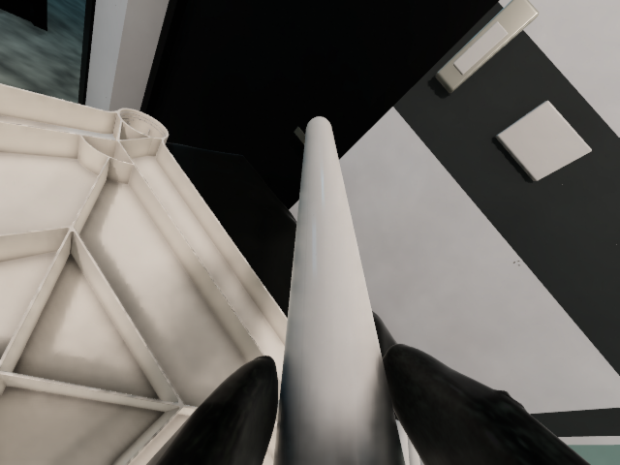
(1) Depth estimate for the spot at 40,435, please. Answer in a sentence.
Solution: The depth is 115 mm.
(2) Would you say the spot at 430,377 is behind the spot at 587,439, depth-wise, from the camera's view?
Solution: No
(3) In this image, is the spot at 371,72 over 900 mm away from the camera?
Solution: No
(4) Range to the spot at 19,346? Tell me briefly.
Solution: Depth: 120 mm.
